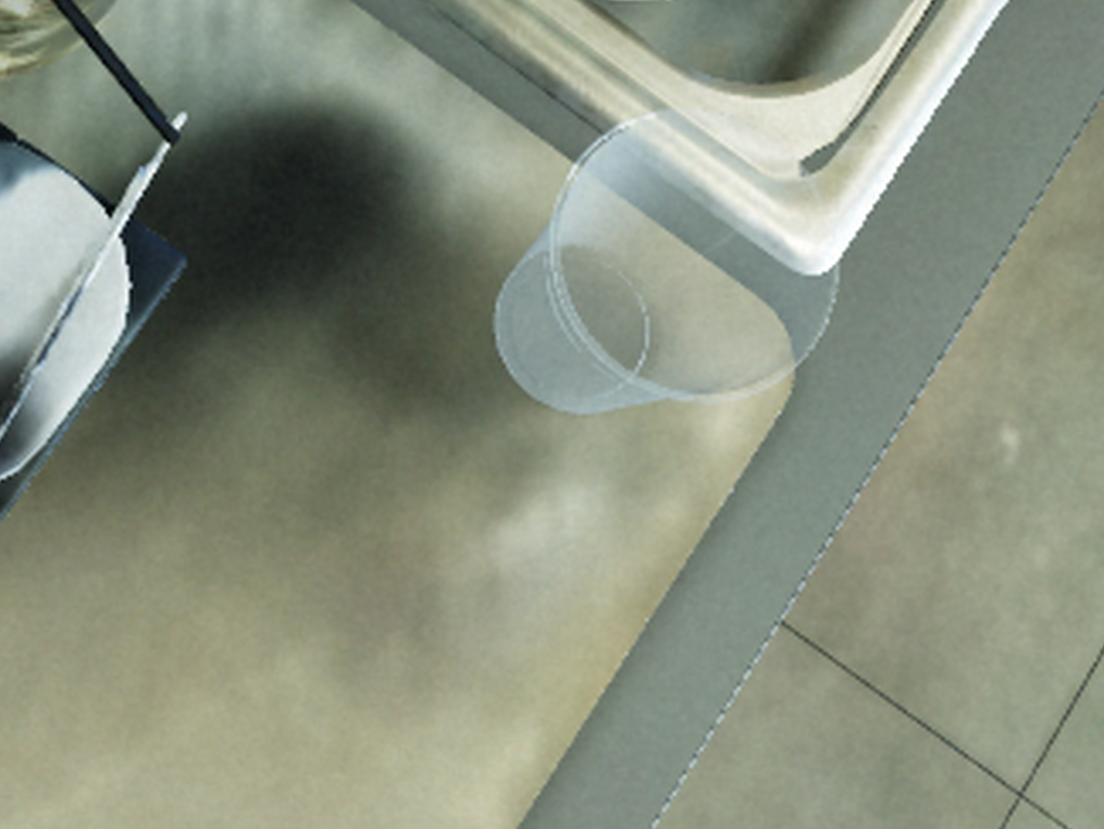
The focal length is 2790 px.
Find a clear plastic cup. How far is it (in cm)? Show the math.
Location: (660, 198)
Edge pixels: (651, 112), (676, 400)
Apparent span = sqrt((676 - 651)^2 + (400 - 112)^2) = 289 px
True span ≈ 8.8 cm
Depth = focal length * true span / apparent span = 2790 * 8.8 / 289 = 85.0 cm
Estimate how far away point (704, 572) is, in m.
0.937
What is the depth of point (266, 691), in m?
0.898
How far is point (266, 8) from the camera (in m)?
0.948
